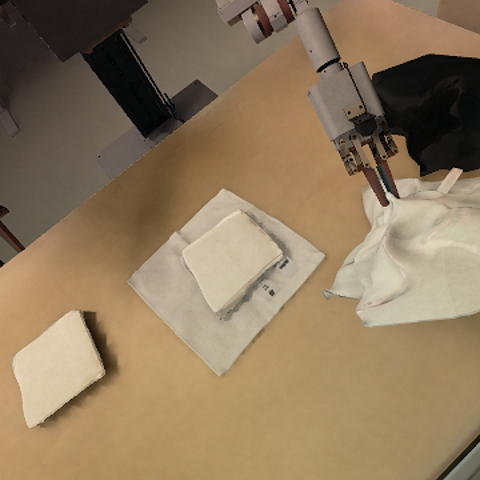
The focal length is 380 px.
the white towel at 182,314 depth	0.74 metres
the folded white towel at 63,372 width	0.16 metres
